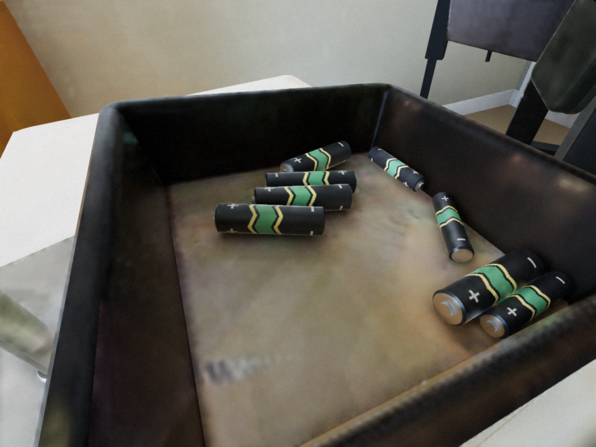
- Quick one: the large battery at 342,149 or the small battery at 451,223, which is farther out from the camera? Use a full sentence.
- Of the small battery at 451,223 and the large battery at 342,149, the one farther from the camera is the large battery.
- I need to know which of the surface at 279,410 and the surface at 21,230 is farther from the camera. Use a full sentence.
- When the surface at 279,410 and the surface at 21,230 are compared by camera distance, the farther is the surface at 21,230.
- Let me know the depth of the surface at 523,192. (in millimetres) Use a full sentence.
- In camera coordinates, the surface at 523,192 has a depth of 127 mm.
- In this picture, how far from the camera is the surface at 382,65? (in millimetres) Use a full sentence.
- In camera coordinates, the surface at 382,65 has a depth of 1477 mm.
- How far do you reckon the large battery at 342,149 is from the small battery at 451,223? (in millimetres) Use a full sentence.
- The straight-line distance between the large battery at 342,149 and the small battery at 451,223 is 77 mm.
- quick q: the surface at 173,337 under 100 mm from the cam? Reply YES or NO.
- YES.
